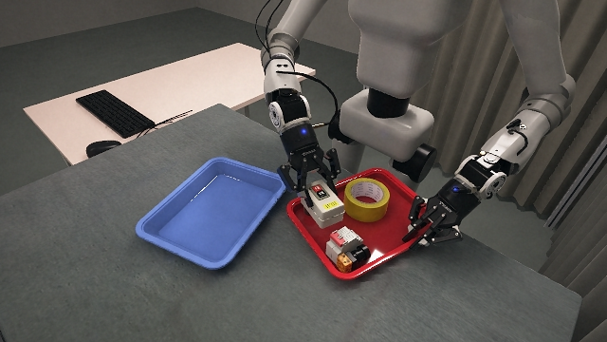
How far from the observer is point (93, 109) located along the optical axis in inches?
52.39

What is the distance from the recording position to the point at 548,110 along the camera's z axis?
704mm

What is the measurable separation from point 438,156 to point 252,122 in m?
1.42

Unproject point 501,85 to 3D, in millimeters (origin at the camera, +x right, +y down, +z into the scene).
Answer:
(986, -428, 1627)

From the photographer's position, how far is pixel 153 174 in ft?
3.10

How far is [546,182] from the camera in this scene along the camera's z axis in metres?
1.75

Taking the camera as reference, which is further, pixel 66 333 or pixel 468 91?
pixel 468 91

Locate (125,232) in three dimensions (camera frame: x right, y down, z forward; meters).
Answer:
(-0.424, 0.146, 0.777)

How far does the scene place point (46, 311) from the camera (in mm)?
627

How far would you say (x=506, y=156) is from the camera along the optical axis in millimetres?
652

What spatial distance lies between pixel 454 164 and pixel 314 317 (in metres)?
1.72

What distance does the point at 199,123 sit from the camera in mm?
1164

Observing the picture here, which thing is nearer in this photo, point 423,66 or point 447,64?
point 423,66

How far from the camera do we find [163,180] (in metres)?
0.92

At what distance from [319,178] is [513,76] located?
1.31 metres

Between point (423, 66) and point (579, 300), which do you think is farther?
point (423, 66)

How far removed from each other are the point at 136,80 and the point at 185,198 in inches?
41.25

